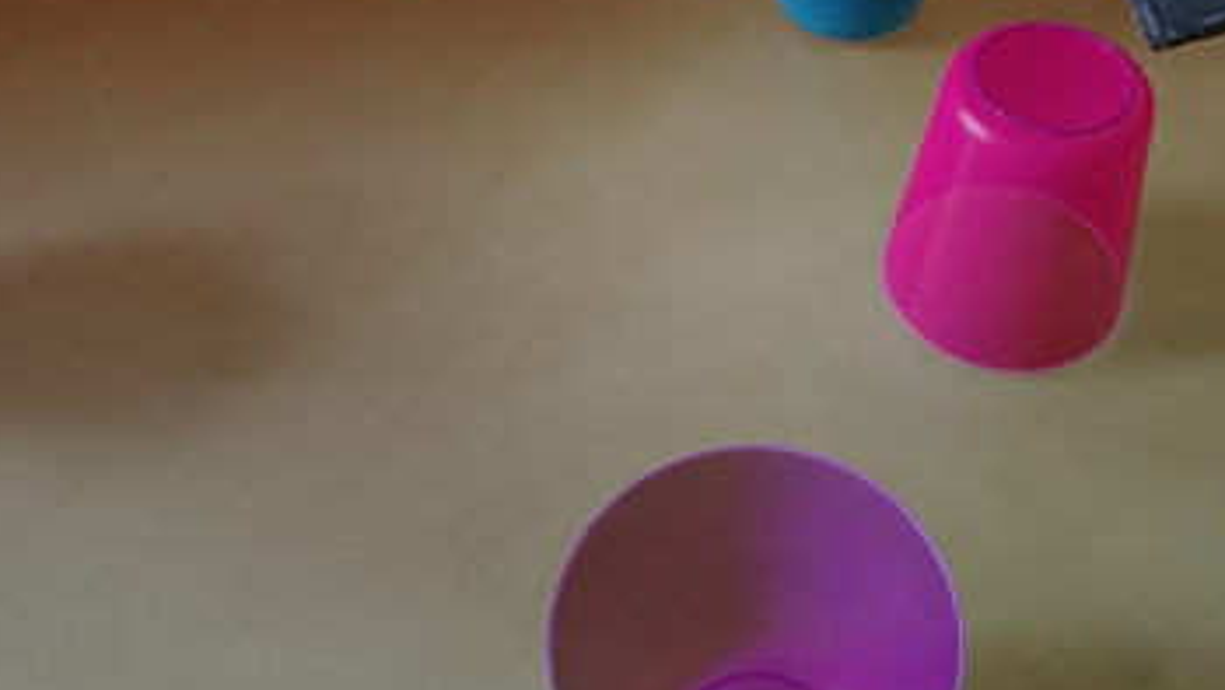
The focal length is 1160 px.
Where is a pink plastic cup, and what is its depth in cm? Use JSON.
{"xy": [999, 285], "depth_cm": 33.0}
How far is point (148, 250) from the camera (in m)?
0.385
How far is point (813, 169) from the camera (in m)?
0.409
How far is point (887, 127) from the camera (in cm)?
42.2
